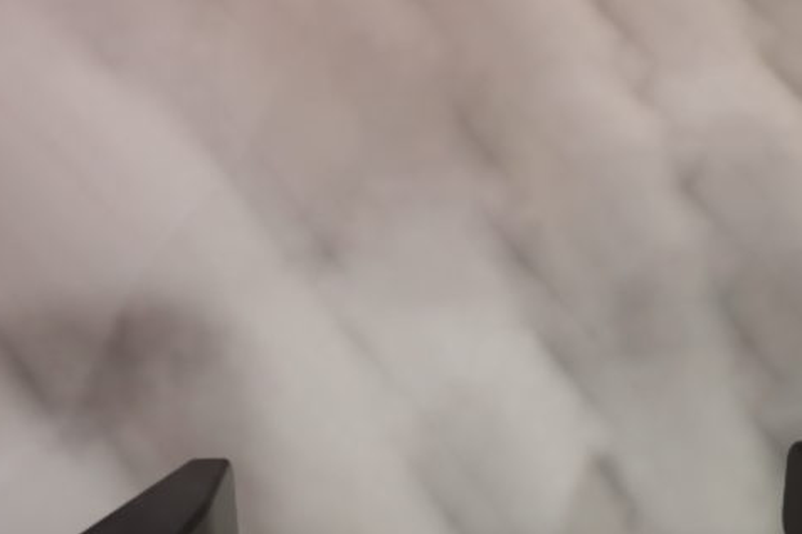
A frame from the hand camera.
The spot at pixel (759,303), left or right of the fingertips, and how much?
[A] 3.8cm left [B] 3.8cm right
B
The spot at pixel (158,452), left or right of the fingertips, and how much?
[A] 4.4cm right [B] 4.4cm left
B
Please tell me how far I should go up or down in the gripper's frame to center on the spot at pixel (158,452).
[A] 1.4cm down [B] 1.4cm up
A
